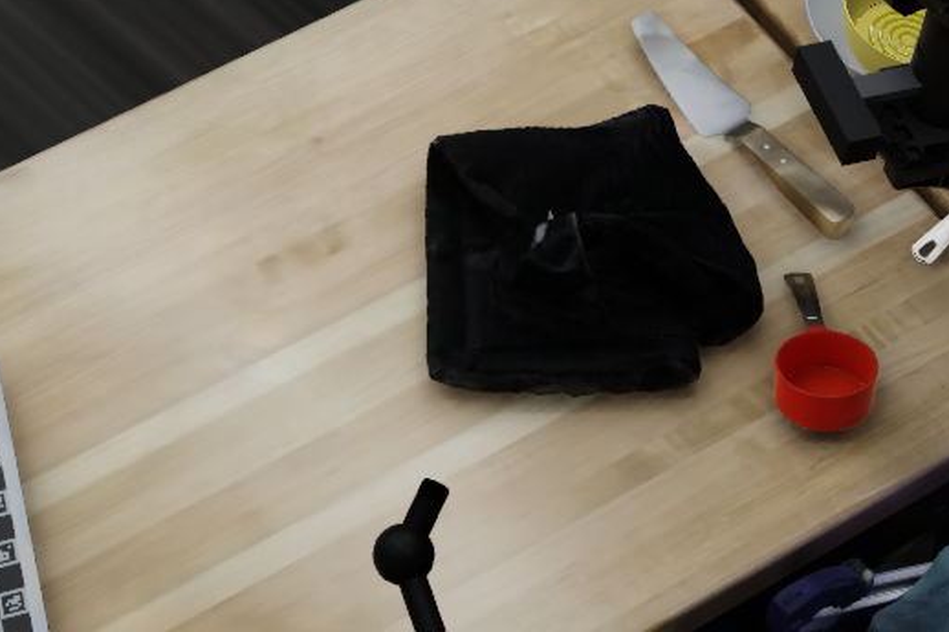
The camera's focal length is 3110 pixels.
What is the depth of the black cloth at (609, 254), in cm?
229.1
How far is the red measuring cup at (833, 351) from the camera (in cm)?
223.1
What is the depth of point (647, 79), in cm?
242.9
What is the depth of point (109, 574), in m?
2.166
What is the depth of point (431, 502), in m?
1.661
